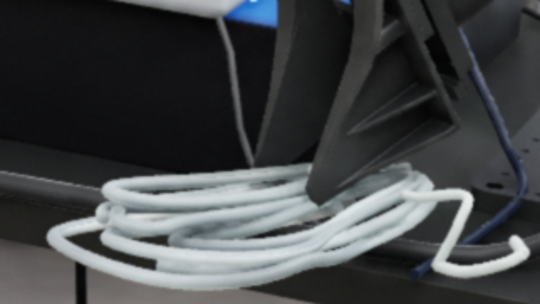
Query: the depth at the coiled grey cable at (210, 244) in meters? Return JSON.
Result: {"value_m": 1.49}
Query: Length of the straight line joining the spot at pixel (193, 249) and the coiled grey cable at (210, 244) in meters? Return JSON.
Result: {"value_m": 0.01}
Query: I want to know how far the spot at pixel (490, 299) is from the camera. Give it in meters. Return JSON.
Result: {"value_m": 1.63}
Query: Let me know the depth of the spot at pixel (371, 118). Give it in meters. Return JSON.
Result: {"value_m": 1.52}
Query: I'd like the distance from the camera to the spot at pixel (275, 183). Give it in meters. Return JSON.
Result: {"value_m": 1.59}
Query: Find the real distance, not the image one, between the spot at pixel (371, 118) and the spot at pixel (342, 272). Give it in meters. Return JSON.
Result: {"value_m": 0.15}
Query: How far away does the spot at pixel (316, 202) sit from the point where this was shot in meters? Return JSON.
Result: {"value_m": 1.53}
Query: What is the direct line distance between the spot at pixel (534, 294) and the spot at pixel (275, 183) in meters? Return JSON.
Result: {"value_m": 0.15}
